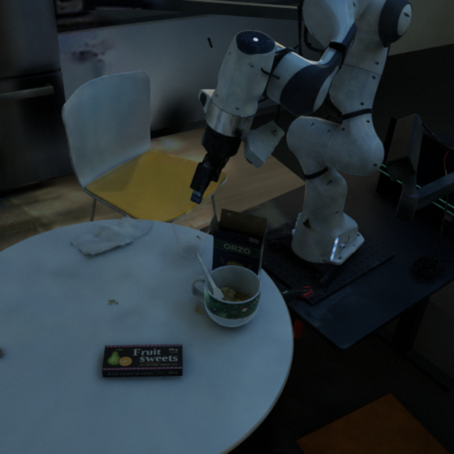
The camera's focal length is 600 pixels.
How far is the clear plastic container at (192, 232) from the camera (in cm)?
151.5
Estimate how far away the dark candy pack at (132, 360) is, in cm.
115.4
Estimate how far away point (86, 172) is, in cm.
223.8
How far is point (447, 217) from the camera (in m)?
1.872
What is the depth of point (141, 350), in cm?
118.9
